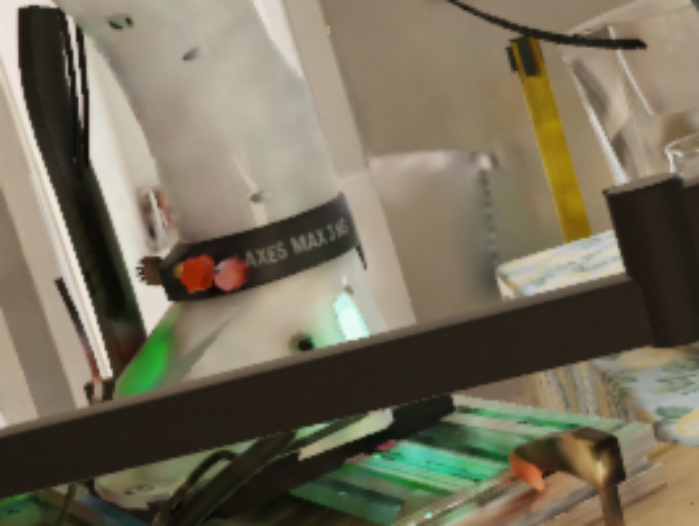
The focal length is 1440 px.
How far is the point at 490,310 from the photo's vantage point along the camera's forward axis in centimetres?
48.1

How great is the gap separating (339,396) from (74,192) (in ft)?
1.64

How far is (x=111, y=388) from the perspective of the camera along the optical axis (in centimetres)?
117.9

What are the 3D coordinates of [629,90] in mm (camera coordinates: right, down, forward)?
(257, -159, 1320)

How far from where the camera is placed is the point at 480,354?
0.48 m

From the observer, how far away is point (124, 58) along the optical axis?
882mm

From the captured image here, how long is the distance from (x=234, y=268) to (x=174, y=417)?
0.38 meters

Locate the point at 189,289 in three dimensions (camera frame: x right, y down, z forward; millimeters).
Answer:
(-99, 16, 897)

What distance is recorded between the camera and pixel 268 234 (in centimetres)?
90.5

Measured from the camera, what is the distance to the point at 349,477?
2.942ft

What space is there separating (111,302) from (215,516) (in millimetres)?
176

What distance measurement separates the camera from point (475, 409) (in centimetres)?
93.1

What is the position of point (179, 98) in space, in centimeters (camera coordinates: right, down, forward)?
(-10.4, -10.1, 89.0)

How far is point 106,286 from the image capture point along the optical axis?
0.96m

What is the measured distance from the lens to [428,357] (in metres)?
0.48
